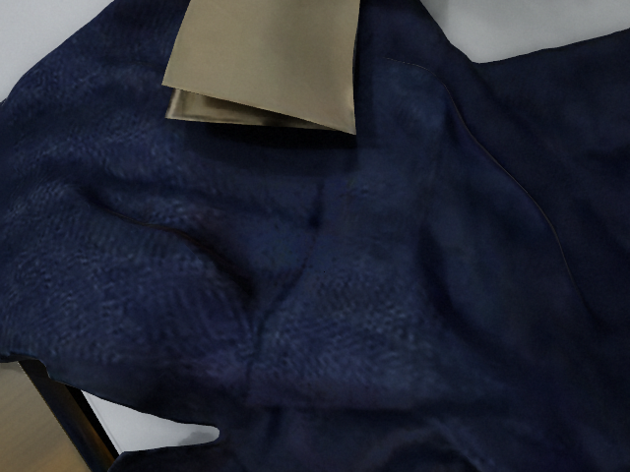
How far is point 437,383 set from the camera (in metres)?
0.261

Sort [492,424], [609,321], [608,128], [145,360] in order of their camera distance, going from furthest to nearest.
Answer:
[608,128], [609,321], [492,424], [145,360]

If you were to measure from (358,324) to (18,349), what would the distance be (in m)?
0.181

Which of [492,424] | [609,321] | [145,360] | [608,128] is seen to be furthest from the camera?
[608,128]

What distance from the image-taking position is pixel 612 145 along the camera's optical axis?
30.2cm

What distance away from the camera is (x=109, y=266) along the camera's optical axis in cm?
23.6

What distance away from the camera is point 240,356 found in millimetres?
259

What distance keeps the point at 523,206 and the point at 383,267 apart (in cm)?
9.6

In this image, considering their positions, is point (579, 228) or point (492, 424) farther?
point (579, 228)

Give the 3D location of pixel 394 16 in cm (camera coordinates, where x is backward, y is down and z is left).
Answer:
(-30.8, -15.3, -5.5)

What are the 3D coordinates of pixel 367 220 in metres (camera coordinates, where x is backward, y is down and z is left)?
(-0.274, -0.009, -0.033)

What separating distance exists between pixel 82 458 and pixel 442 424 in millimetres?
211

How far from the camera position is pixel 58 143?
0.898ft

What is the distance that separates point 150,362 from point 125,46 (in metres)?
0.197

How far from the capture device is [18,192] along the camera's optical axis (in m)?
0.267

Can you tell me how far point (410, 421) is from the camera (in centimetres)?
26.4

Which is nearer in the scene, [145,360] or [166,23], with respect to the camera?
[145,360]

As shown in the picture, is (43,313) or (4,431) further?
(4,431)

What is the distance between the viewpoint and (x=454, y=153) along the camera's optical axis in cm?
27.8

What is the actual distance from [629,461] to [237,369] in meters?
0.240

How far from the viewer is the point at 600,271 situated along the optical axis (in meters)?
0.286

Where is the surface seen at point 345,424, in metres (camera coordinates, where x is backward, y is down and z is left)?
(-0.265, 0.113, -0.018)

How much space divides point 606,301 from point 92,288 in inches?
12.14
